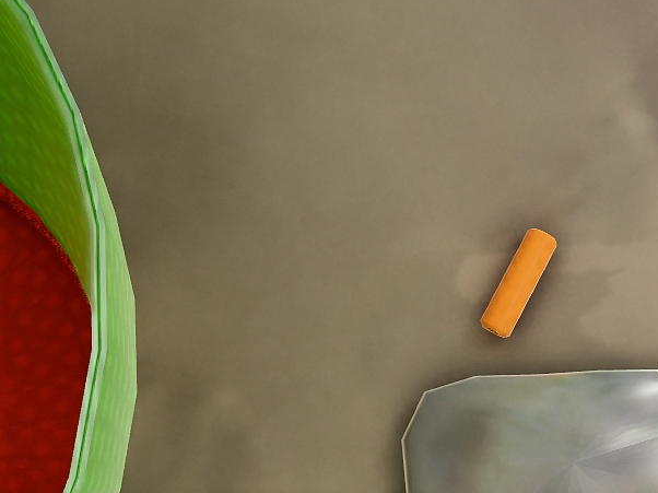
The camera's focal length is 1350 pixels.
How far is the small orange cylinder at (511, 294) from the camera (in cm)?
52.6
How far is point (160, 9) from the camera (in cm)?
58.3
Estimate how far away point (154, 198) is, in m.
0.561
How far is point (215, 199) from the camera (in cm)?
55.8
